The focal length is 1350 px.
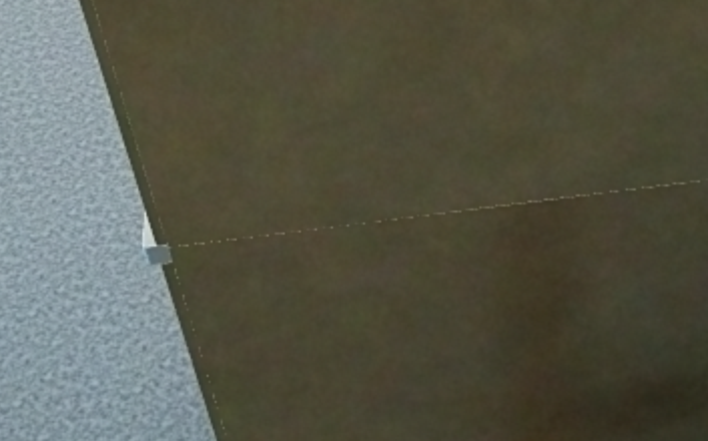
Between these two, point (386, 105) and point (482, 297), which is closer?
point (386, 105)

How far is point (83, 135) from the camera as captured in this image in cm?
211.8

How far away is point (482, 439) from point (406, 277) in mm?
209

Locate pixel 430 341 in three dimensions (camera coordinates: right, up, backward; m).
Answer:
(0.059, -0.094, -1.044)

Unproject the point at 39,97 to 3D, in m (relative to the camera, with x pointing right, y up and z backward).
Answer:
(-0.521, 0.204, -2.207)

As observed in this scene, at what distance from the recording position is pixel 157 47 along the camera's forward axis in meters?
0.842

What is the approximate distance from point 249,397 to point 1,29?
4.865 feet

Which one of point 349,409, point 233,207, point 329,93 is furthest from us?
point 349,409

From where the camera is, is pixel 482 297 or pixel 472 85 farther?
pixel 482 297

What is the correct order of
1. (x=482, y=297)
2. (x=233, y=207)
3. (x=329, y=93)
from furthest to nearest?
(x=482, y=297) → (x=233, y=207) → (x=329, y=93)

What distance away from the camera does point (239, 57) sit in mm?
851

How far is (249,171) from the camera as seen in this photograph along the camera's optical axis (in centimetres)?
91.6

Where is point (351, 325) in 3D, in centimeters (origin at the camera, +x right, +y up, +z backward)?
(-0.2, -8.0, -102.7)

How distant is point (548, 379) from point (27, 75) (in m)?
1.423

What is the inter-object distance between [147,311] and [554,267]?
3.052ft

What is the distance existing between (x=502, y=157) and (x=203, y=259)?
8.94 inches

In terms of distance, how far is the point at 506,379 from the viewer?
1.079 metres

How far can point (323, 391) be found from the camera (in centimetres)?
107.9

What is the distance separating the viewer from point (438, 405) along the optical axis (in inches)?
43.21

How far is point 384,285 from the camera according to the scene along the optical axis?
999 millimetres

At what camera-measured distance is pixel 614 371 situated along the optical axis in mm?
1079

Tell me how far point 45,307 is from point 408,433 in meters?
0.868
